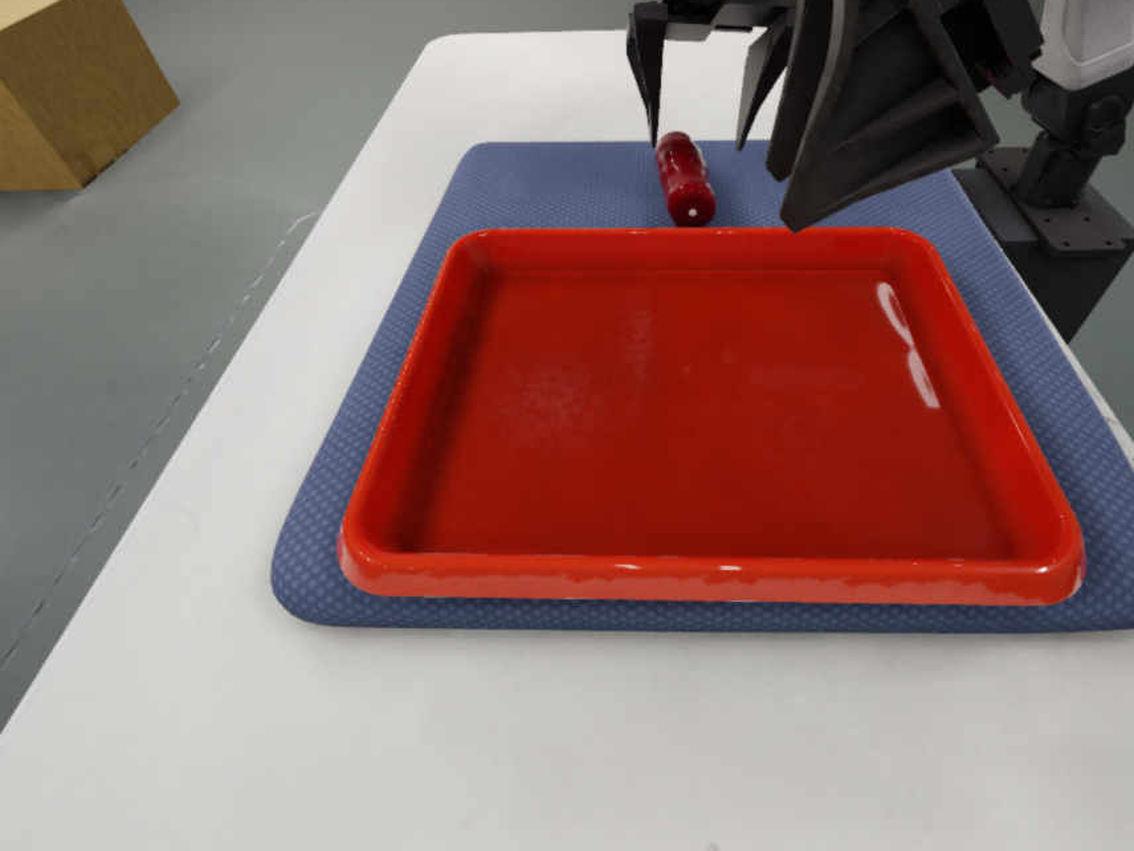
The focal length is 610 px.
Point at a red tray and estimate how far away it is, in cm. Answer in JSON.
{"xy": [709, 481], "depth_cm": 31.9}
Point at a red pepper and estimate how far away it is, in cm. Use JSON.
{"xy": [685, 174], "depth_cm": 46.3}
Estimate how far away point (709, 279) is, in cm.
43.3
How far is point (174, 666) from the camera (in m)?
0.298
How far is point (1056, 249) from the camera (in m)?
0.588
